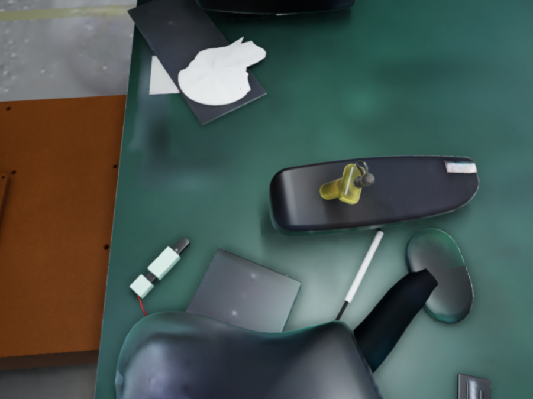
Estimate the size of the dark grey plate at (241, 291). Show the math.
True size ≈ 8.2 cm
Edges: (201, 279), (289, 316)
Size in pixels = √((289 - 201)² + (316 - 279)²) = 95 px
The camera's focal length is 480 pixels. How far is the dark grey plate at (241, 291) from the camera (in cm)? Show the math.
Distance from the camera = focal length · true size / size in pixels = 480 · 8.2 / 95 = 41.4 cm
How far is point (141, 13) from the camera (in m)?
0.583
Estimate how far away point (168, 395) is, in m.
0.363
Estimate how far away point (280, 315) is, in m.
0.399
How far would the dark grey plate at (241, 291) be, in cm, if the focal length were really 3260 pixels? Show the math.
Distance from the camera = focal length · true size / size in pixels = 3260 · 8.2 / 95 = 281.4 cm
